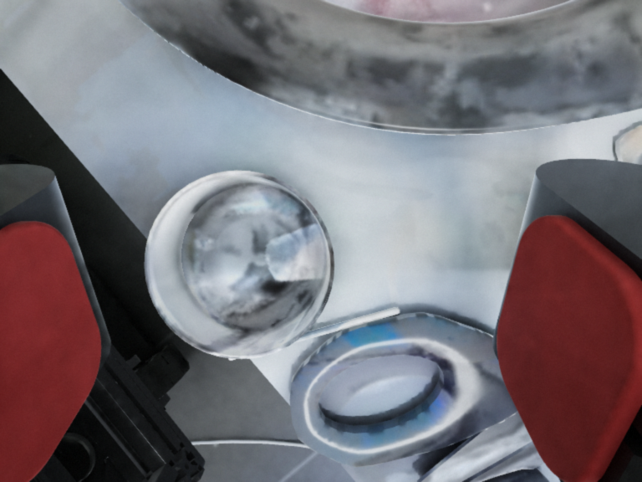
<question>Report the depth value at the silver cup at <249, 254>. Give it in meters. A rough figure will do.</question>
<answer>It's 0.11 m away.</answer>
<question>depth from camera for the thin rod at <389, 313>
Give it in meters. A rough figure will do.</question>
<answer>Maybe 0.11 m.</answer>
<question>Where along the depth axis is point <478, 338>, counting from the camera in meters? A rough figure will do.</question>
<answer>About 0.11 m.</answer>
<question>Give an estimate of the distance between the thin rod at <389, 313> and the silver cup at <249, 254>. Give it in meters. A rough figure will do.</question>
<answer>Around 0.04 m, point to point.</answer>
